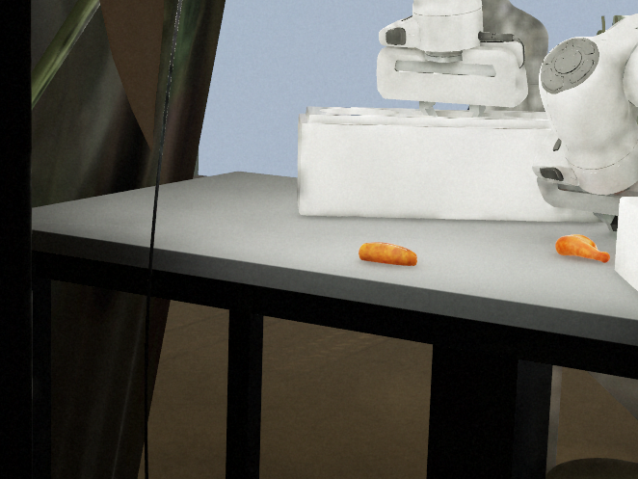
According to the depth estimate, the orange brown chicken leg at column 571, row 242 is 1.66 m from the camera.
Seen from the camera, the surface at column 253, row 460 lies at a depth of 2.30 m.
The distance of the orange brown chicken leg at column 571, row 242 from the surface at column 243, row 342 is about 0.73 m.
